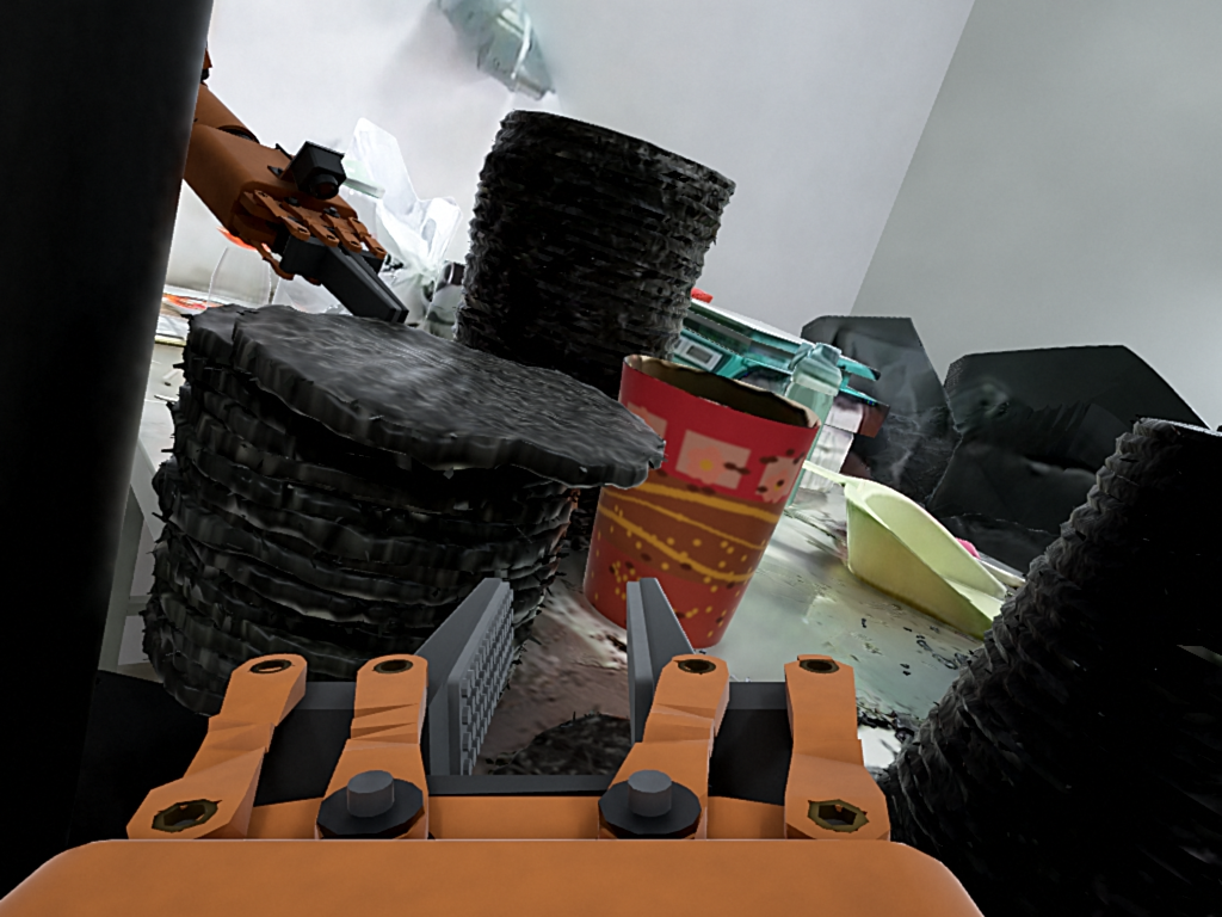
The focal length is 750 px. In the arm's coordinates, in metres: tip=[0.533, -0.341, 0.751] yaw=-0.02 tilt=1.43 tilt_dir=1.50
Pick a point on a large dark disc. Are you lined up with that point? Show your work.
Large dark disc: at (260, 434)
Going straight down, the gripper lands: below the image
Error right in the image ≈ -0.134 m
Error up in the image ≈ 0.133 m
Image right, in the arm's axes = (cos(yaw), sin(yaw)) = (cos(-0.02), sin(-0.02)) = (1.000, -0.020)
Image up, in the arm's axes = (-sin(yaw), cos(yaw)) = (0.020, 1.000)
Move = error right × image right + error up × image up = -0.134 × (1.000, -0.020) + 0.133 × (0.020, 1.000) = (-0.131, 0.136) m
Target = tip + move = (0.533, -0.341) + (-0.131, 0.136) = (0.402, -0.205) m
Length of the move = √((-0.131)² + 0.136²) = 0.189 m
Lined up (within 0.02 m)? 0.189 ≥ 0.02, so no
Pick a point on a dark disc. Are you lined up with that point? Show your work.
Dark disc: at (340, 481)
Going straight down, the gripper lands: below the image
Error right in the image ≈ -0.096 m
Error up in the image ≈ 0.126 m
Image right, in the arm's axes = (cos(yaw), sin(yaw)) = (cos(-0.02), sin(-0.02)) = (1.000, -0.020)
Image up, in the arm's axes = (-sin(yaw), cos(yaw)) = (0.020, 1.000)
Move = error right × image right + error up × image up = -0.096 × (1.000, -0.020) + 0.126 × (0.020, 1.000) = (-0.093, 0.128) m
Target = tip + move = (0.533, -0.341) + (-0.093, 0.128) = (0.440, -0.213) m
Length of the move = √((-0.093)² + 0.128²) = 0.158 m
Lined up (within 0.02 m)? 0.158 ≥ 0.02, so no
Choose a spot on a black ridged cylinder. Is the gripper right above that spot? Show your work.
Black ridged cylinder: at (492, 426)
Going straight down, the gripper lands: below the image
Error right in the image ≈ -0.041 m
Error up in the image ≈ 0.110 m
Image right, in the arm's axes = (cos(yaw), sin(yaw)) = (cos(-0.02), sin(-0.02)) = (1.000, -0.020)
Image up, in the arm's axes = (-sin(yaw), cos(yaw)) = (0.020, 1.000)
Move = error right × image right + error up × image up = -0.041 × (1.000, -0.020) + 0.110 × (0.020, 1.000) = (-0.039, 0.111) m
Target = tip + move = (0.533, -0.341) + (-0.039, 0.111) = (0.494, -0.230) m
Length of the move = √((-0.039)² + 0.111²) = 0.118 m
Lined up (within 0.02 m)? 0.118 ≥ 0.02, so no
